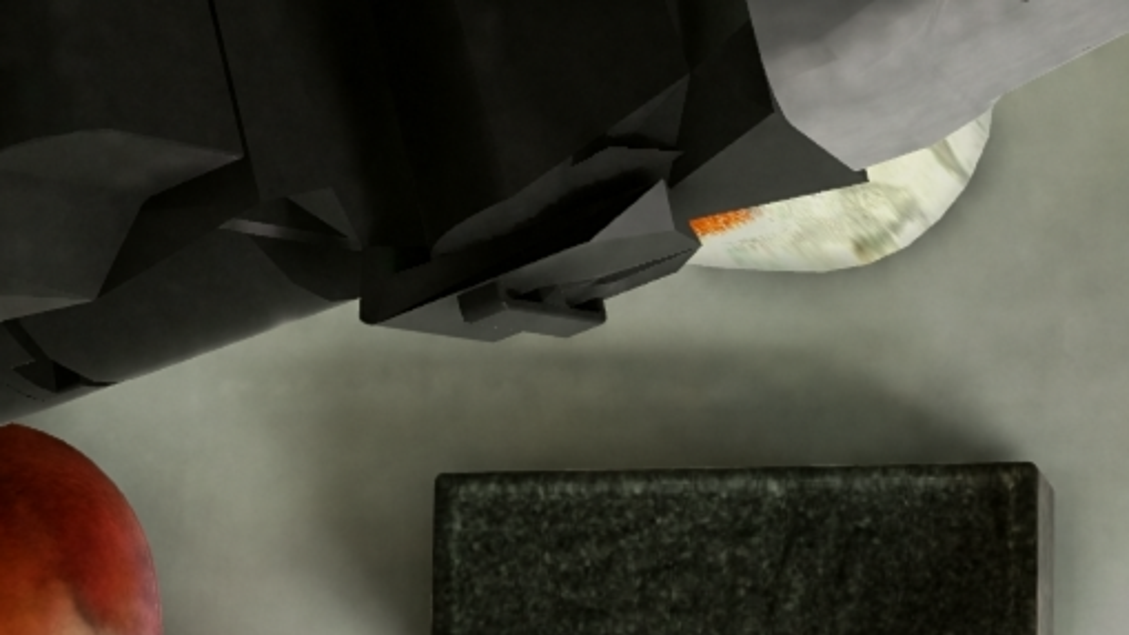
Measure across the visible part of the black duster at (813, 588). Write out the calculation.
Actual size: about 12.7 cm
Edge pixels: (432, 592), (1053, 586)
Size in the image = sqrt((1053 - 432)^2 + (592 - 586)^2) = 621 px
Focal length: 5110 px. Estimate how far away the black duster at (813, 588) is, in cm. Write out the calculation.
Distance from the camera = focal length * actual size / size in the image = 5110 * 12.7 / 621 = 104.5 cm
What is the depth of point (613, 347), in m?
1.08
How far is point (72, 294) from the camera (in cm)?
78.0
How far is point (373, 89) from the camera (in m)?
0.81
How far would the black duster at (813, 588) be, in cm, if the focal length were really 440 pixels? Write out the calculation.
Distance from the camera = focal length * actual size / size in the image = 440 * 12.7 / 621 = 9.0 cm
